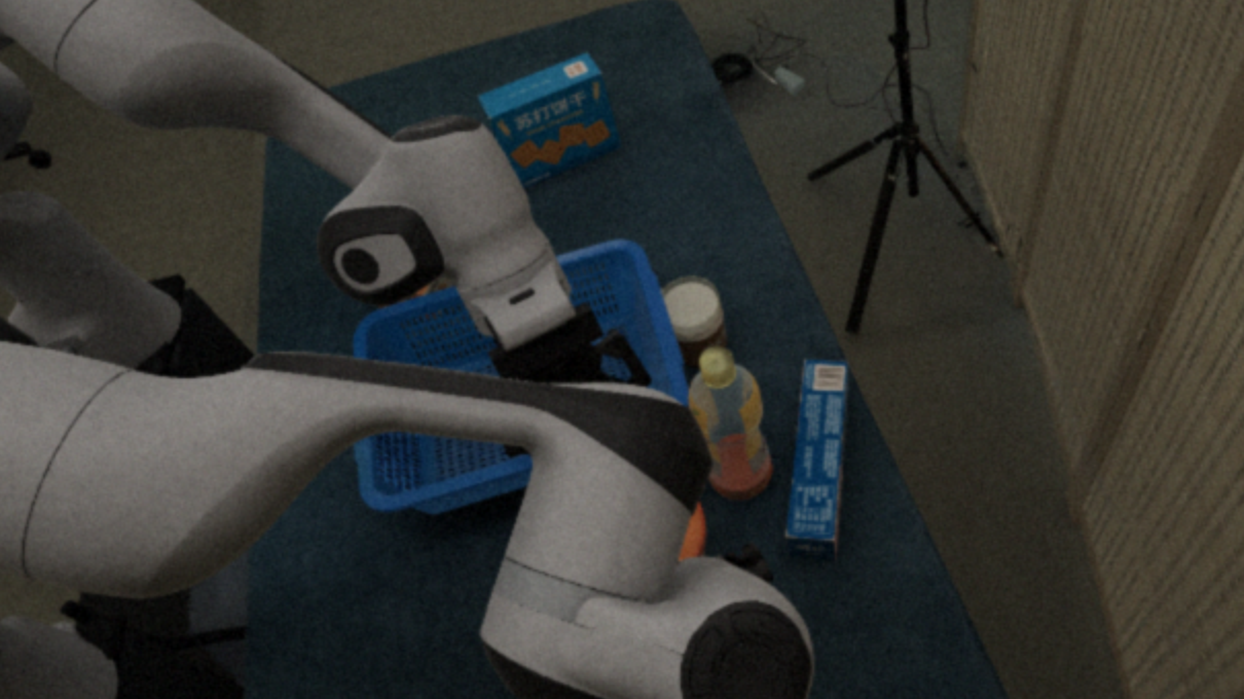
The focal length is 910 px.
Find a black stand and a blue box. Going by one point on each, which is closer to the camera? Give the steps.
Black stand: at (901, 35), depth ≈ 164.0 cm
Blue box: at (547, 140), depth ≈ 126.9 cm
Compare the depths: 126.9 < 164.0
Answer: blue box
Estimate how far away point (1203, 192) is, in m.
1.05
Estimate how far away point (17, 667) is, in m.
0.83
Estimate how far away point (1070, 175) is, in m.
1.54
